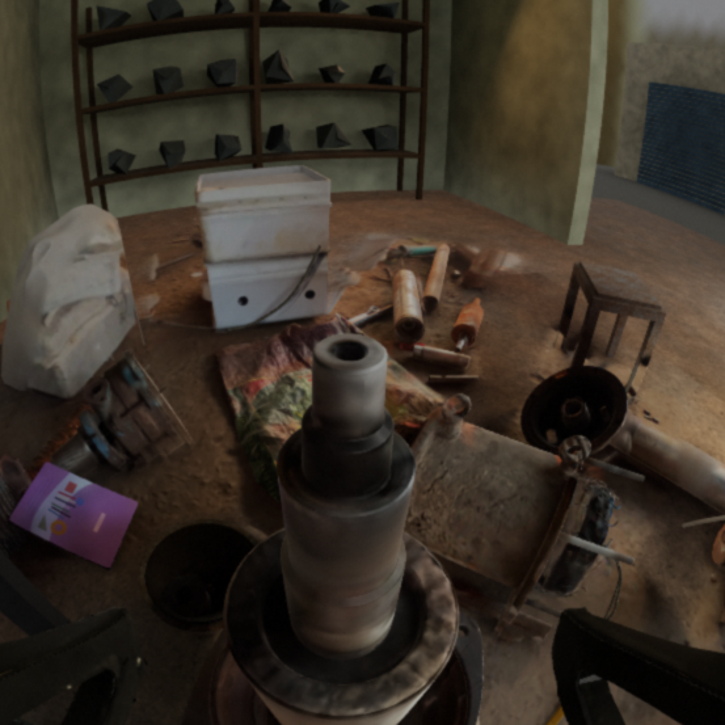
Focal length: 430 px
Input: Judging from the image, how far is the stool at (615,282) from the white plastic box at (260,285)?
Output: Approximately 1113 millimetres.
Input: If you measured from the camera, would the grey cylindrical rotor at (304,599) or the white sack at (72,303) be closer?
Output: The grey cylindrical rotor.
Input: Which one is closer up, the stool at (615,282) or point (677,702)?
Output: Point (677,702).
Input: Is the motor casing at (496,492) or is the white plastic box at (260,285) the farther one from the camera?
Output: The white plastic box.
